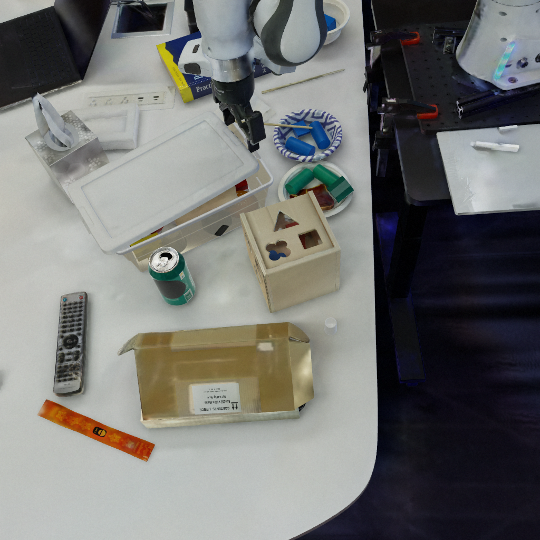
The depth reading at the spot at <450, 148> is 103.2 cm.
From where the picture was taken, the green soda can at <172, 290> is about 103.3 cm away.
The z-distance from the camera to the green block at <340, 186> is 114.6 cm.
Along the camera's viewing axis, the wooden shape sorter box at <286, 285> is 99.9 cm out.
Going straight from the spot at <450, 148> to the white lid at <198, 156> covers 47.2 cm.
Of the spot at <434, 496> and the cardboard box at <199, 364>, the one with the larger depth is the spot at <434, 496>.
